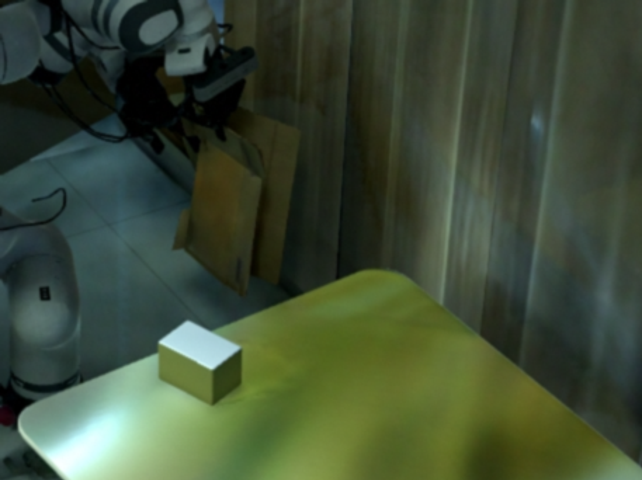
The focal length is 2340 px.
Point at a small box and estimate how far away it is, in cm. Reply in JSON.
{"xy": [217, 360], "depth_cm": 325.5}
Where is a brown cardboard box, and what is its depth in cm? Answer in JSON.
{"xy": [254, 178], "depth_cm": 389.3}
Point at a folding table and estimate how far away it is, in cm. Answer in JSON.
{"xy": [326, 476], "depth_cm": 318.8}
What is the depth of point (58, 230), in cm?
371.1
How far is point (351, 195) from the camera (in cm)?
395.3
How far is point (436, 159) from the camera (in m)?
3.695
